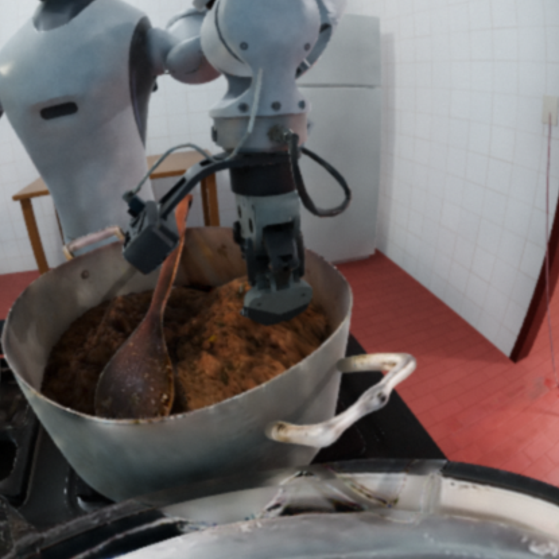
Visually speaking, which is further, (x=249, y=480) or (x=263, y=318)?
(x=263, y=318)

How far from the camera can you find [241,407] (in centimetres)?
20.3

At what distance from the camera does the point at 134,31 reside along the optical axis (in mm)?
444

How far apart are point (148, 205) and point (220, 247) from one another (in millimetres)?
206

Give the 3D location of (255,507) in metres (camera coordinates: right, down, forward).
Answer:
(-0.012, 0.141, 0.188)

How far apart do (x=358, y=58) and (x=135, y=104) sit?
1706 mm

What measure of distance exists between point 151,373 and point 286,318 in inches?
5.16

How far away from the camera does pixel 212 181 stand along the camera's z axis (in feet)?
6.071

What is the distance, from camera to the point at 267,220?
26.2 cm

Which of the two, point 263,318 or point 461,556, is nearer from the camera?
point 461,556

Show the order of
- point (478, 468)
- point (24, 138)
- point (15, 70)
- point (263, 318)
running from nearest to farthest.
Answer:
point (478, 468) → point (263, 318) → point (15, 70) → point (24, 138)

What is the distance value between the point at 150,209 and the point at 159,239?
0.133 ft

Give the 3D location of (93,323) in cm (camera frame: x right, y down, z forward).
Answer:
(-22.4, 6.0, 38.8)

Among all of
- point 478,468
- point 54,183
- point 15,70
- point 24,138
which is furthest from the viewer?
point 54,183

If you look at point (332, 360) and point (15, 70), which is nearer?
point (332, 360)

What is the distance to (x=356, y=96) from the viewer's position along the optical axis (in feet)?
6.027

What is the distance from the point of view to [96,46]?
0.409 meters

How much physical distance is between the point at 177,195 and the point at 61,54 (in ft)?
1.356

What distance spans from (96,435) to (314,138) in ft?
6.412

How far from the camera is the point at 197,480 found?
216mm

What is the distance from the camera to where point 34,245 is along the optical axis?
66.85 inches

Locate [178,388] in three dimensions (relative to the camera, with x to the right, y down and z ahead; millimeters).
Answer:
(-85, 96, 288)

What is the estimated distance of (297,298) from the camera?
30.9 centimetres
